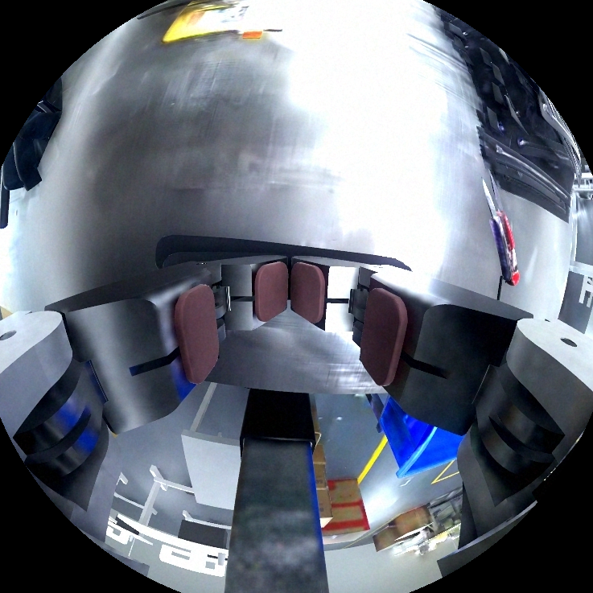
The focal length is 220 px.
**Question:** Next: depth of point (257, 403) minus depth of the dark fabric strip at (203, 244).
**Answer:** about 27.8 cm

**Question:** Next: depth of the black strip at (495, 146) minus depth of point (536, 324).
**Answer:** about 9.0 cm

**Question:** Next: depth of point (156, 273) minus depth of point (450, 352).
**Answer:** about 2.4 cm

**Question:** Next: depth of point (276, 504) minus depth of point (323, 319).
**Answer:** about 10.5 cm

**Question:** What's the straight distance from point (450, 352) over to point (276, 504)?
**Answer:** about 33.8 cm

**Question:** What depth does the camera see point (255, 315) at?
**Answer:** about 10.8 cm

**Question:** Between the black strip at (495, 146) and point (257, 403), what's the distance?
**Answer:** about 55.7 cm

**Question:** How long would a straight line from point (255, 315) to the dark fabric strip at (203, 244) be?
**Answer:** about 7.2 cm

